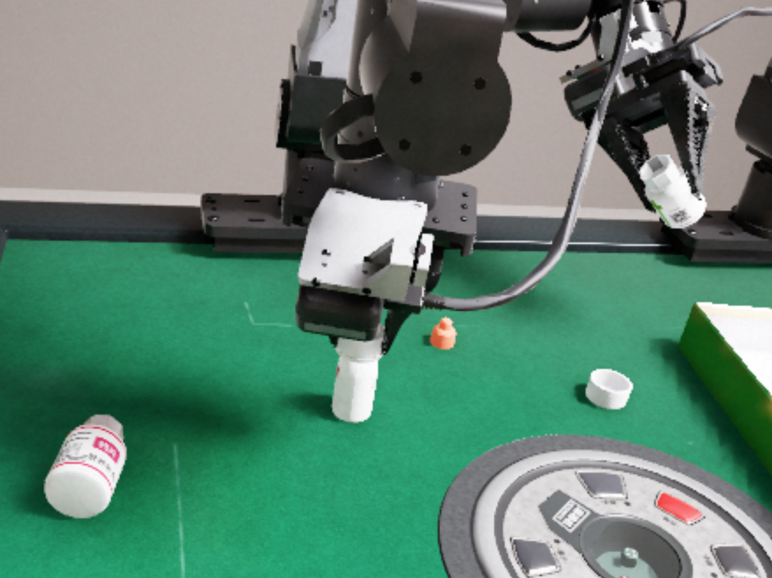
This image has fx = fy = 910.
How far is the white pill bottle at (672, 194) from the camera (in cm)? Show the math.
Real span ~ 6.0 cm
Edge pixels: (647, 159), (693, 222)
Span in the image = sqrt((693 - 647)**2 + (222 - 159)**2) = 78 px
Depth = focal length * real span / span in the image = 910 * 6.0 / 78 = 70.0 cm
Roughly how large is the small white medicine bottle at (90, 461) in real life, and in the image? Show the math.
Real span ~ 6.5 cm
Edge pixels: (66, 514), (112, 417)
Span in the image = sqrt((112 - 66)**2 + (514 - 417)**2) = 107 px
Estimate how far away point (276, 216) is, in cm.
79.2
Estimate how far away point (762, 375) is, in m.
0.72
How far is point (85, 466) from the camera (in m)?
0.49
